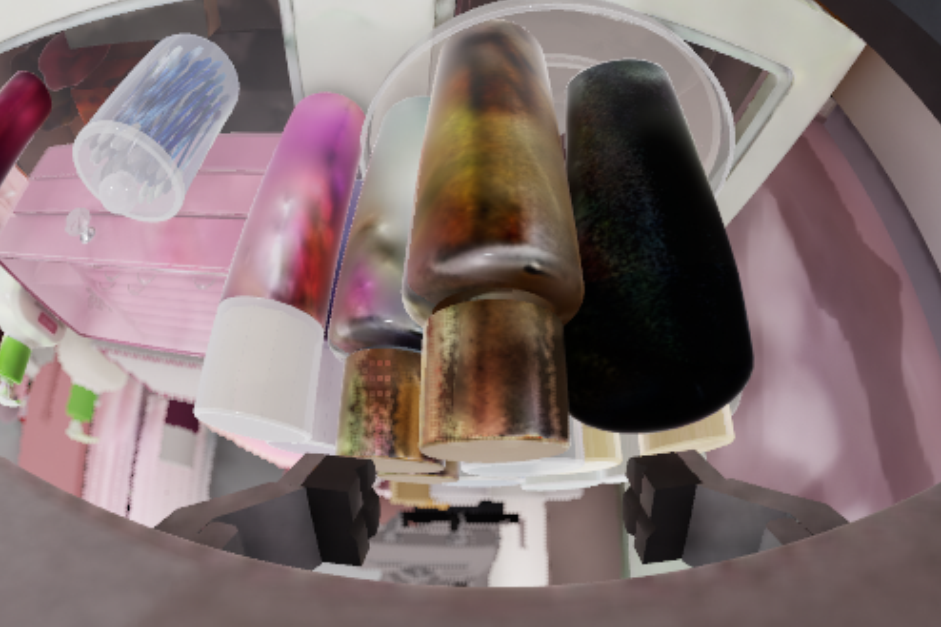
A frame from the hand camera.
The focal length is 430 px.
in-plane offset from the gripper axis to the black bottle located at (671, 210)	2.5 inches right, 2.6 inches up
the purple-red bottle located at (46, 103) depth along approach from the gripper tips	3.5 inches
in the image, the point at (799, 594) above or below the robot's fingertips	below
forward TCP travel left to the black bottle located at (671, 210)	2.7 inches
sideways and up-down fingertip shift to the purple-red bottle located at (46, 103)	12.4 inches left, 6.5 inches up
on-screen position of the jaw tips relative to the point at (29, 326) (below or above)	below
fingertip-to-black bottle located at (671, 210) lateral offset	2.5 inches right
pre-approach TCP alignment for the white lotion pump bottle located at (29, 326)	15.0 inches left, 0.1 inches up
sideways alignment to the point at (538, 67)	0.6 inches right
